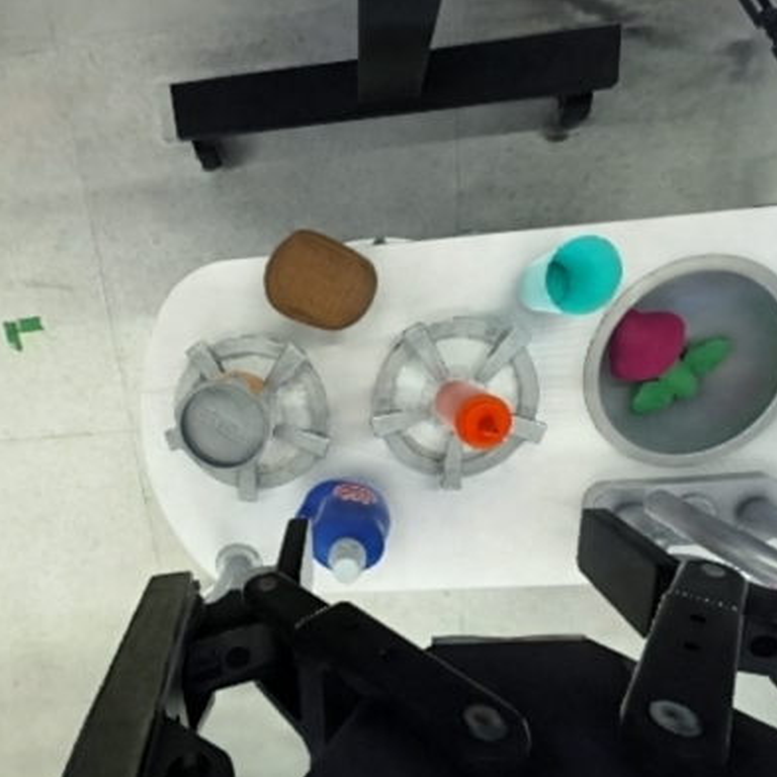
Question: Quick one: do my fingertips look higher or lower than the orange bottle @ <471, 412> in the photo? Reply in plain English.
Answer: The fingertips are lower in the photo.

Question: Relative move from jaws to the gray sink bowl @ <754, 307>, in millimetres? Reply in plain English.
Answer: 293 mm right, 74 mm up and 254 mm forward in the gripper frame.

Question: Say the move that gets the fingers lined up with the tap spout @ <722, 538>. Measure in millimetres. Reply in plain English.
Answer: 179 mm right and 49 mm down.

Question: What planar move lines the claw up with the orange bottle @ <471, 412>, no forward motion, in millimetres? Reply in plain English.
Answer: 47 mm right and 12 mm up, then it's aligned.

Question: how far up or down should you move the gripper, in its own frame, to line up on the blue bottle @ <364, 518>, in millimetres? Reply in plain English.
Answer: The gripper's vertical error to the blue bottle @ <364, 518>, expressed in its own frame, is 70 mm down.

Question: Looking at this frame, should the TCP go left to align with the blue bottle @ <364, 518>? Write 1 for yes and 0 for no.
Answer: 1

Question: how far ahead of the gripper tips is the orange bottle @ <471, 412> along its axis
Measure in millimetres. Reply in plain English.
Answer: 137 mm along the approach axis.

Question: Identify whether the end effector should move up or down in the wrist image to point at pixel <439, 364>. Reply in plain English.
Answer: Move the hand up.

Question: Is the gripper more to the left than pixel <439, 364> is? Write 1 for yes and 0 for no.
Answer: 1

